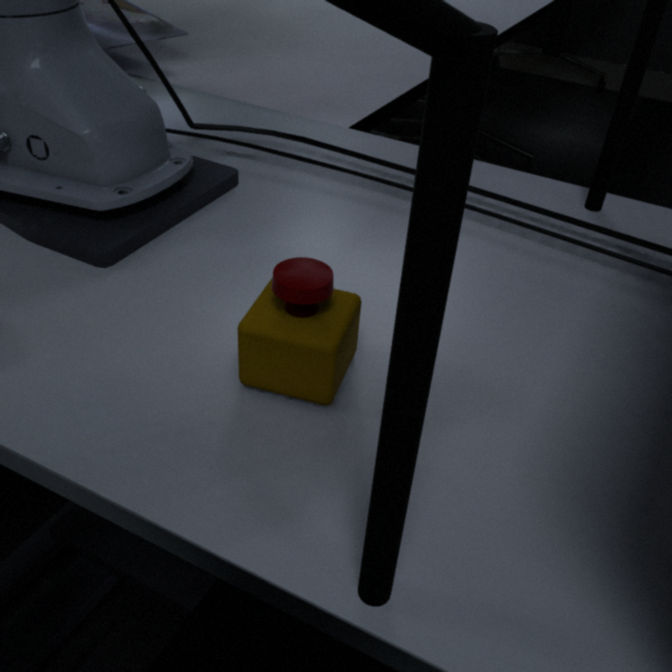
Question: From the camera's point of view, is the point at column 119, row 22 more than 50 cm away? Answer in JSON.
Answer: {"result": true}

Question: How far off is the point at column 161, row 206 from the emergency stop button at column 312, row 323 in centimetres? Answer in JSON.
Answer: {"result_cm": 27.7}

Question: Please identify which of the emergency stop button at column 312, row 323 and the point at column 104, row 600 is nearest the camera. Answer in JSON.
Answer: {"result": "emergency stop button at column 312, row 323"}

Question: Find the depth of the point at column 139, row 31. Give it in centimetres. Answer in JSON.
Answer: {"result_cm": 107.6}

